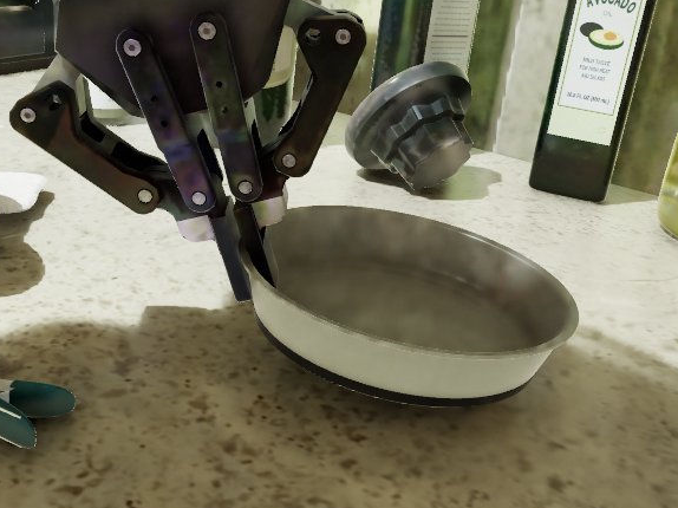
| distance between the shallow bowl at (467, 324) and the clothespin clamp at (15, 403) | 17.4 cm. |
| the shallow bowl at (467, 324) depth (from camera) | 35.3 cm. |
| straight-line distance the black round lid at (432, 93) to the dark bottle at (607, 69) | 11.5 cm. |
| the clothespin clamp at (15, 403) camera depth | 29.1 cm. |
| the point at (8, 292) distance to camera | 37.5 cm. |
